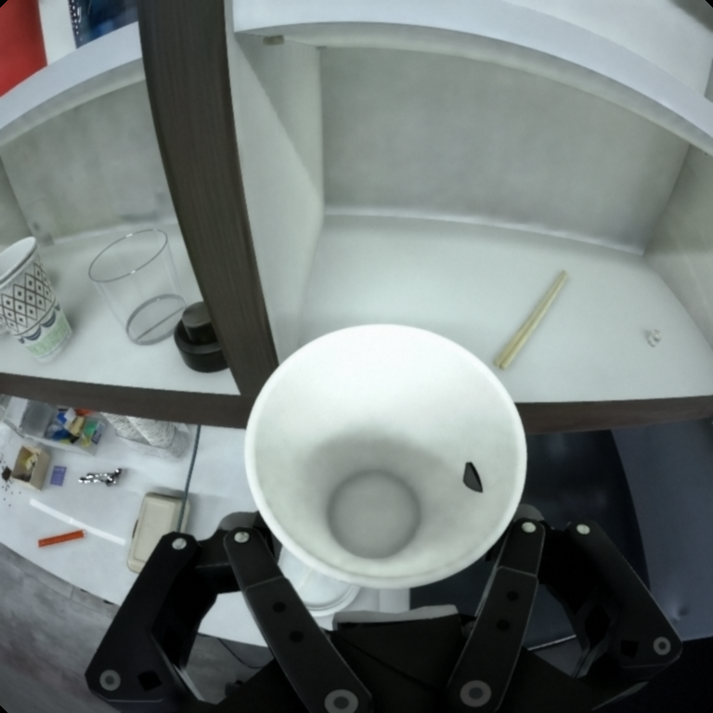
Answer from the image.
Hey, which is nearer the camera, pixel 450,594 or the clear container at 147,275?
The clear container at 147,275

Find the distance between the white patterned paper cup at 25,296 and the clear container at 147,275.
Approximately 5.7 inches

Tell me if the white patterned paper cup at 25,296 is farther away than pixel 19,199. (yes/no)
No

How far is pixel 37,499 beyond pixel 338,194 as seen from the camera?
Approximately 11.4 inches

